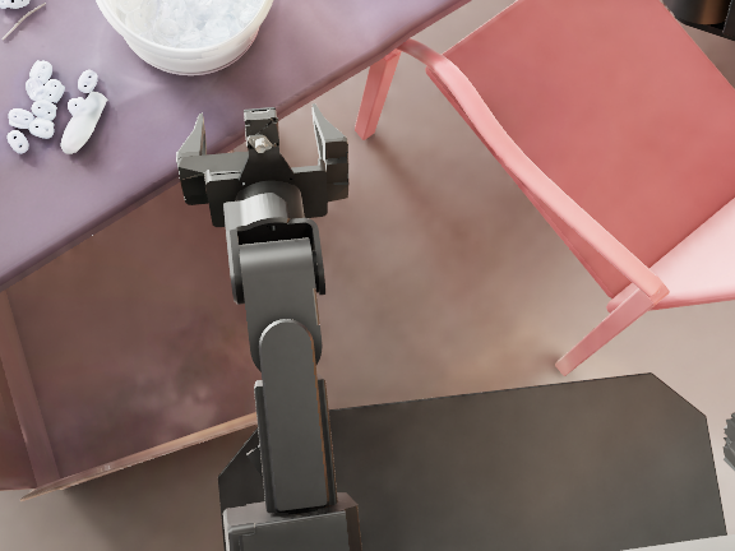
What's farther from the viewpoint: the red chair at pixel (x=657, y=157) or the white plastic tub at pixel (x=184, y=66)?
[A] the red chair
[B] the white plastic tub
[A]
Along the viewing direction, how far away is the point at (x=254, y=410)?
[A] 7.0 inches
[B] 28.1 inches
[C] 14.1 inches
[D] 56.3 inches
[D]
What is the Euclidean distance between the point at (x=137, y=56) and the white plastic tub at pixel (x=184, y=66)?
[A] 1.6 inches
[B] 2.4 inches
[B]
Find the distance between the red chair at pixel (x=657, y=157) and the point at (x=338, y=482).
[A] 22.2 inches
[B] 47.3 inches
[A]
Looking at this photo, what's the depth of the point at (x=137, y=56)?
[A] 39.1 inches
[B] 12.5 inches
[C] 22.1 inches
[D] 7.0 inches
[A]
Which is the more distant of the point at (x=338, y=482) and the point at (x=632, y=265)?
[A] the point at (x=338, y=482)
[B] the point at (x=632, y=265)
[A]
